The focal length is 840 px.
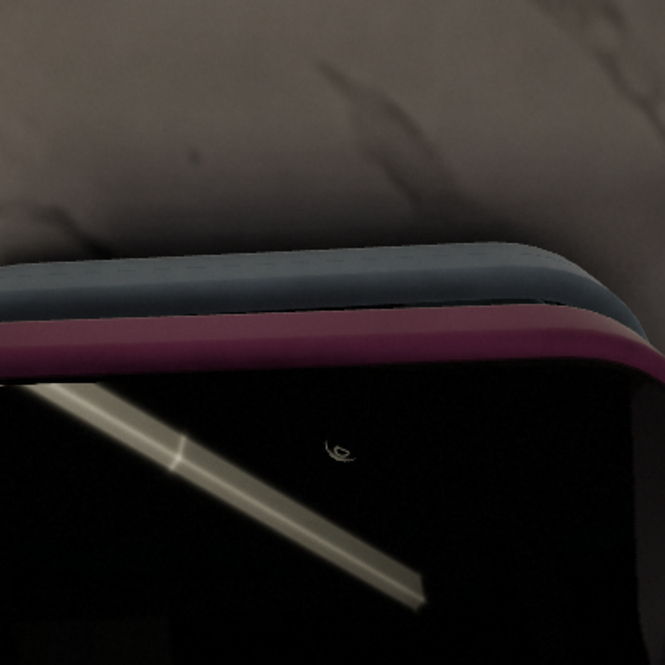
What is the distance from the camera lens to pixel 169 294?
7.4 centimetres

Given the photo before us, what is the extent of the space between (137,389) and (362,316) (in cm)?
1.7

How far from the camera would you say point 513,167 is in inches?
3.46

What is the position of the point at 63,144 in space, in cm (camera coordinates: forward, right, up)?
(8.0, -2.6, 1.8)

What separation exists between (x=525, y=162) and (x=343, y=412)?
0.139 ft

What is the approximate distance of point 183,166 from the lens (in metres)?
0.083

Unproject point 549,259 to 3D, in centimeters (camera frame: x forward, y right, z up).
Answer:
(8.2, 2.0, 0.7)

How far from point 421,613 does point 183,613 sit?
18 millimetres

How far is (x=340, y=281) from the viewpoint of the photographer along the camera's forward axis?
7.5 centimetres

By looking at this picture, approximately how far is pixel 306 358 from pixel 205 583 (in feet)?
0.063

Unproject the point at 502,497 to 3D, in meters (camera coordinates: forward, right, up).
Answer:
(0.061, 0.012, -0.012)

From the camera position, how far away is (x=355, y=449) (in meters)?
0.058

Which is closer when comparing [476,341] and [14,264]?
[476,341]

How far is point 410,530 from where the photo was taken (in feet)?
0.201

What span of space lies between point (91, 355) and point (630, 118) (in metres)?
0.061

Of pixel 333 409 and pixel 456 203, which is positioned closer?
pixel 333 409

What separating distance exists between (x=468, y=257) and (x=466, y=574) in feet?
0.100

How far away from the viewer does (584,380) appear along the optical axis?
0.191ft

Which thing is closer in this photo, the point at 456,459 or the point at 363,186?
the point at 456,459

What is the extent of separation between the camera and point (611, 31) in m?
0.084

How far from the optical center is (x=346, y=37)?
81 mm
